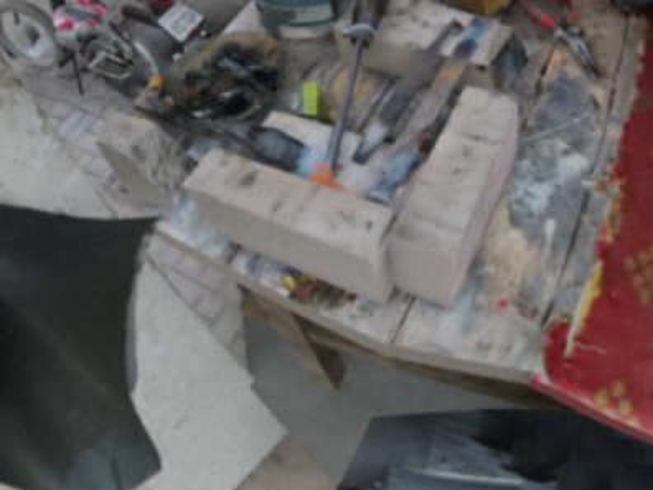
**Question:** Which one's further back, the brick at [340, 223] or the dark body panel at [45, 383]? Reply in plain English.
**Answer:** The brick.

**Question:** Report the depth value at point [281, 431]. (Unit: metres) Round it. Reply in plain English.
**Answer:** The depth is 1.64 m.

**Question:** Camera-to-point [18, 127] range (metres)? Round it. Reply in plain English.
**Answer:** I'd estimate 0.54 m.

